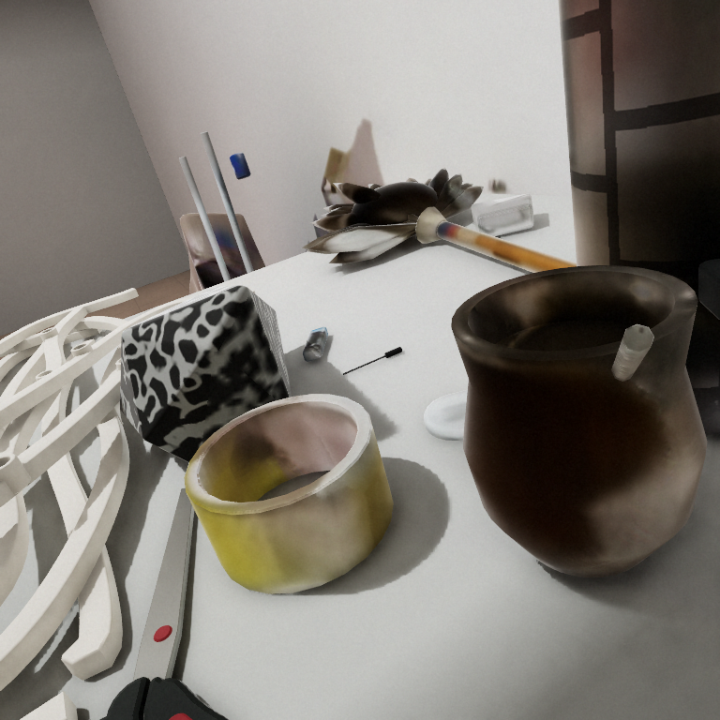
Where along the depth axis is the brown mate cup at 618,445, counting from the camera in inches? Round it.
6 inches
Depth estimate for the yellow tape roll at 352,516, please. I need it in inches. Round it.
9 inches
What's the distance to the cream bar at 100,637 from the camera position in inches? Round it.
9 inches
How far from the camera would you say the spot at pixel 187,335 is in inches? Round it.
12 inches
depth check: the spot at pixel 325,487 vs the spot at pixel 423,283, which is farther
the spot at pixel 423,283
